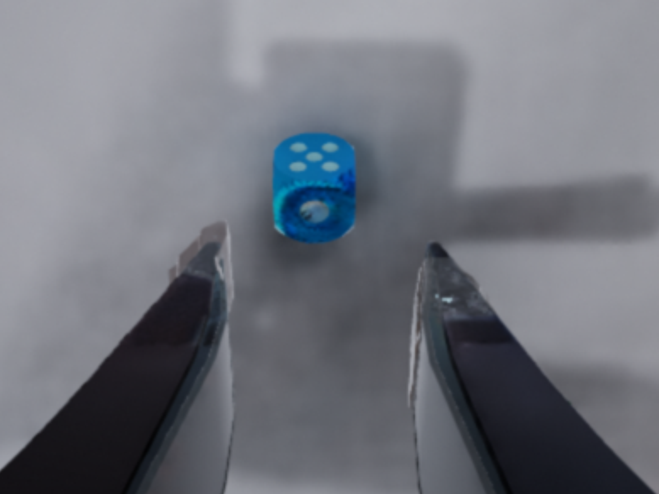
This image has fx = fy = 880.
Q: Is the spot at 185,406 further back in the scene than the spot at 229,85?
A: no
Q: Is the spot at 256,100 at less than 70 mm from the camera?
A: no
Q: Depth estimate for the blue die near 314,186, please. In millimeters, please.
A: Depth: 126 mm.
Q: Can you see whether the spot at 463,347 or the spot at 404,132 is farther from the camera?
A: The spot at 404,132, by depth.
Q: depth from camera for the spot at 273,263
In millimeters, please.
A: Maybe 154 mm.
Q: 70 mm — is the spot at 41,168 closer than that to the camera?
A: no
